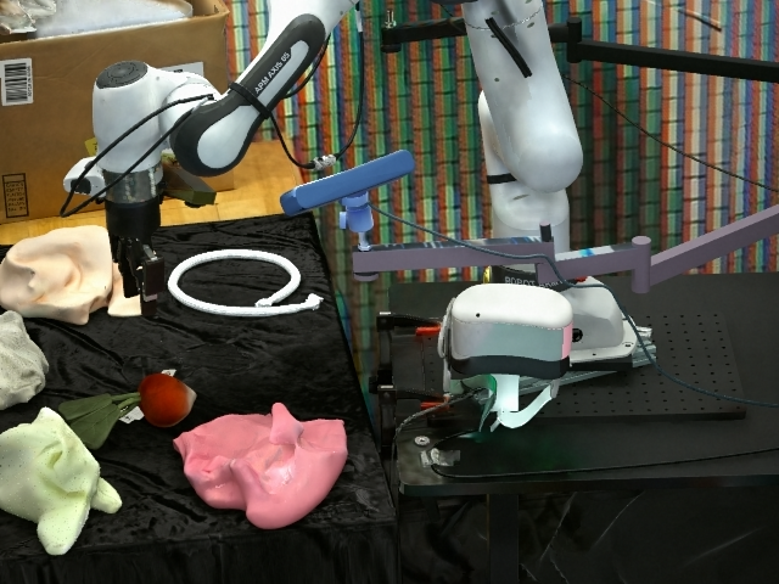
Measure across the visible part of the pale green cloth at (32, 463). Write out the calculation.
Actual size ~ 16.9 cm
Edges: (5, 430), (82, 525)
Size in the image = sqrt((82 - 5)**2 + (525 - 430)**2) = 122 px
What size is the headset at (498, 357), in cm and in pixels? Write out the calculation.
Actual size ~ 16.9 cm
Edges: (448, 356), (569, 359)
Size in the image = sqrt((569 - 448)**2 + (359 - 356)**2) = 121 px
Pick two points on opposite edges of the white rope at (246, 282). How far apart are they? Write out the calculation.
Actual size ~ 20.0 cm
Edges: (167, 282), (299, 282)
Size in the image = 299 - 167 = 132 px
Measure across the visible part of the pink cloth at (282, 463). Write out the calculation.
Actual size ~ 21.8 cm
Edges: (192, 486), (346, 448)
Size in the image = sqrt((346 - 192)**2 + (486 - 448)**2) = 159 px
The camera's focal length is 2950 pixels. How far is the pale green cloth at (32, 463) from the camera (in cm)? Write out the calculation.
Depth = focal length * actual size / size in the image = 2950 * 16.9 / 122 = 408.6 cm
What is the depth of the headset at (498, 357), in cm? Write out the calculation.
Depth = focal length * actual size / size in the image = 2950 * 16.9 / 121 = 412.0 cm
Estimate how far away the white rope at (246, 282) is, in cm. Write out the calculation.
Depth = focal length * actual size / size in the image = 2950 * 20.0 / 132 = 447.0 cm
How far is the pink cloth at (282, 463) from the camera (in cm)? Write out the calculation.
Depth = focal length * actual size / size in the image = 2950 * 21.8 / 159 = 404.5 cm
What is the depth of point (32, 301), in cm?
437.1
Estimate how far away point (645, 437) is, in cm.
415.2
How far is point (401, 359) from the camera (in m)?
4.367
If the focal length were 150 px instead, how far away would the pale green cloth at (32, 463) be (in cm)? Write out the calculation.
Depth = focal length * actual size / size in the image = 150 * 16.9 / 122 = 20.8 cm
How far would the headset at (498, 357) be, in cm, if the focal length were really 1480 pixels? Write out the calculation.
Depth = focal length * actual size / size in the image = 1480 * 16.9 / 121 = 206.7 cm
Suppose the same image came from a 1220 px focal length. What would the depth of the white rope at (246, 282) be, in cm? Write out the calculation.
Depth = focal length * actual size / size in the image = 1220 * 20.0 / 132 = 184.8 cm
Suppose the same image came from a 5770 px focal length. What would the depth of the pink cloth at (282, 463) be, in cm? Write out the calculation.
Depth = focal length * actual size / size in the image = 5770 * 21.8 / 159 = 791.1 cm
